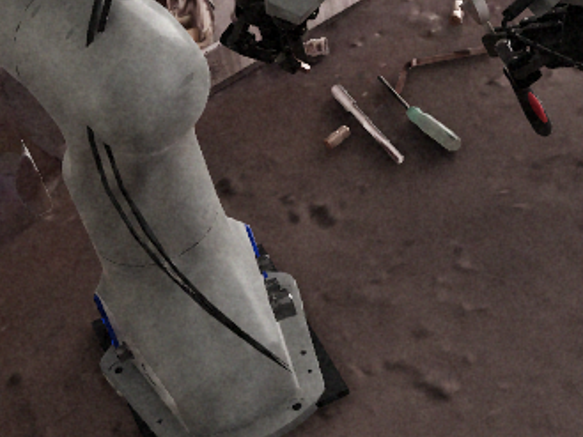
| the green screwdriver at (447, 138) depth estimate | 1.55 m |
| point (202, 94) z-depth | 1.18 m |
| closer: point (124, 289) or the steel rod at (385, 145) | point (124, 289) |
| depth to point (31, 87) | 1.22 m |
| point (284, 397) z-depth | 1.37 m |
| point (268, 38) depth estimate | 1.57 m |
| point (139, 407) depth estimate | 1.41 m |
